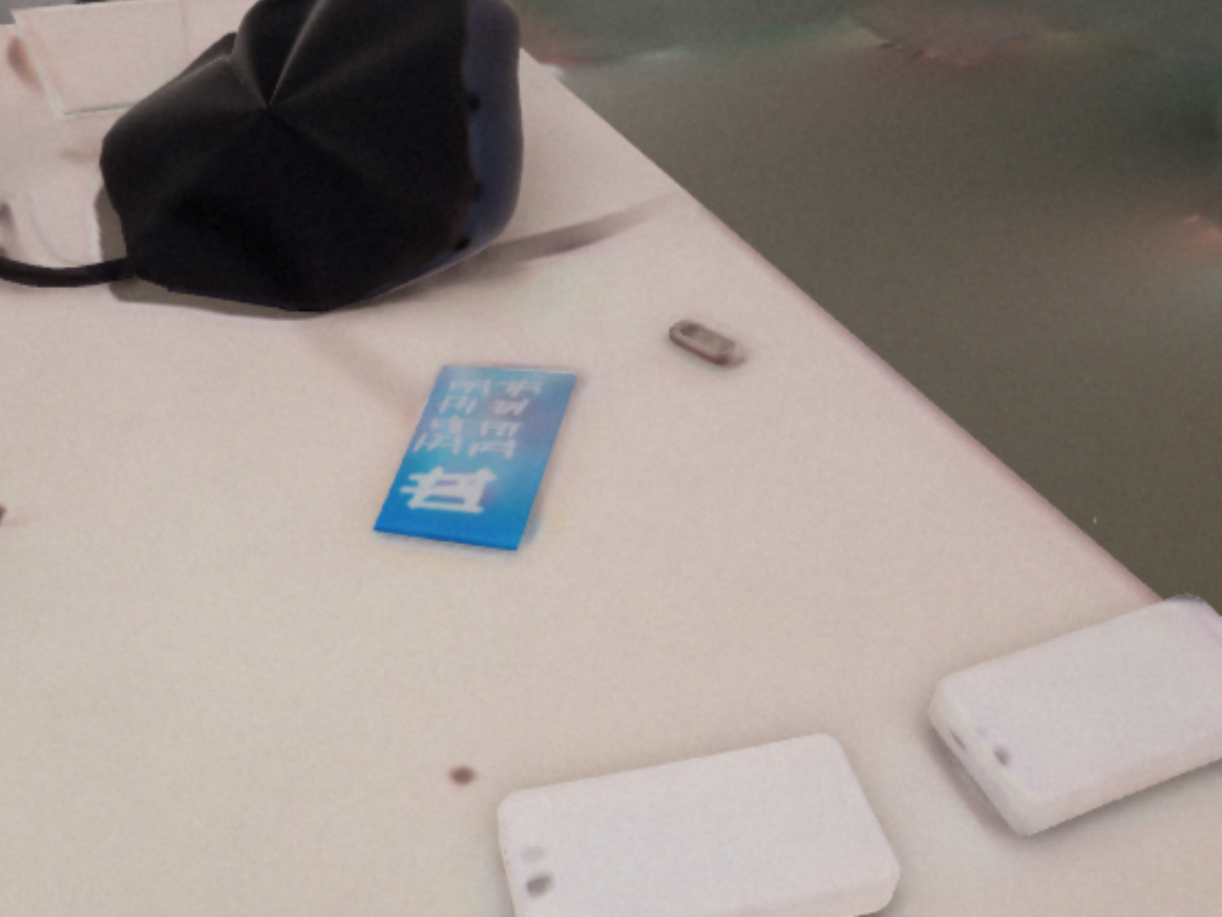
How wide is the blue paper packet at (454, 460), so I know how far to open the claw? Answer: 8.1 centimetres
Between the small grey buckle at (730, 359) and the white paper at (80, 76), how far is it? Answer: 63.7 centimetres
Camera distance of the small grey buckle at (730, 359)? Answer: 77.6 centimetres
